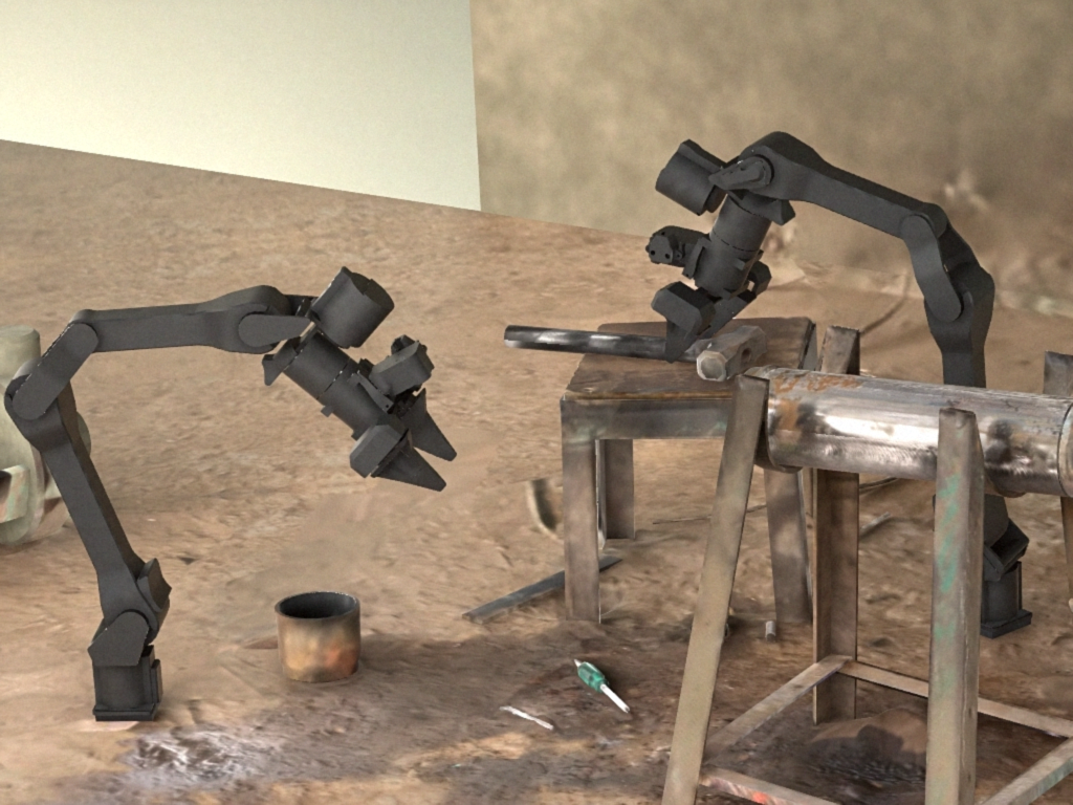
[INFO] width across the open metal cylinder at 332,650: 0.09 meters
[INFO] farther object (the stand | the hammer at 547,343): the hammer
